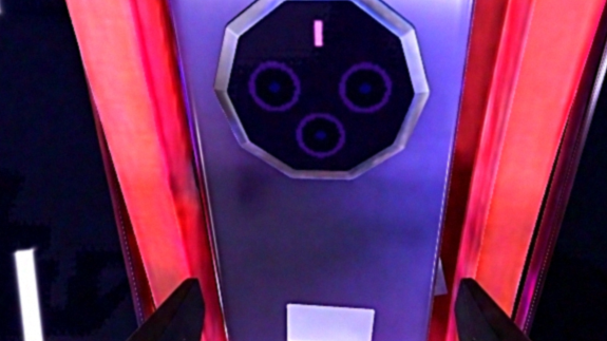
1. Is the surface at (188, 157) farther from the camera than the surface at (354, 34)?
yes
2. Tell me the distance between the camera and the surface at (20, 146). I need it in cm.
13.0 centimeters
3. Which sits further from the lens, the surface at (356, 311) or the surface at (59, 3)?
the surface at (356, 311)
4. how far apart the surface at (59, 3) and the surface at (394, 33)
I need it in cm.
8.4 centimeters
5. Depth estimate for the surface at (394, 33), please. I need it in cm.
10.3 centimeters
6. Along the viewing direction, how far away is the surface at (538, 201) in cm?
11.6 centimeters
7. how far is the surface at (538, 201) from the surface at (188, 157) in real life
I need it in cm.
10.5 centimeters
